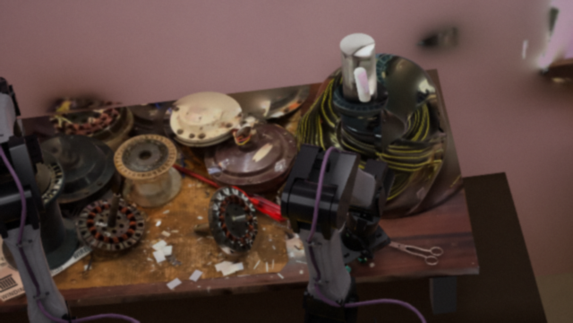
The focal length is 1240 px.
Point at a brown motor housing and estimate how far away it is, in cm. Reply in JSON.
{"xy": [247, 153], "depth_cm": 249.8}
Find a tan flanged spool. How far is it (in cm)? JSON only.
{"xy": [140, 167], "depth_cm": 246.9}
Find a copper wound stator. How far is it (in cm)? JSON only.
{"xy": [102, 216], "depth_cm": 245.2}
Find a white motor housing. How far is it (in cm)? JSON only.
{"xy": [203, 111], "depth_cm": 255.0}
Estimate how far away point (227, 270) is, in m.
2.367
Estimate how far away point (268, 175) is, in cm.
246.6
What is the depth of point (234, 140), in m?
2.533
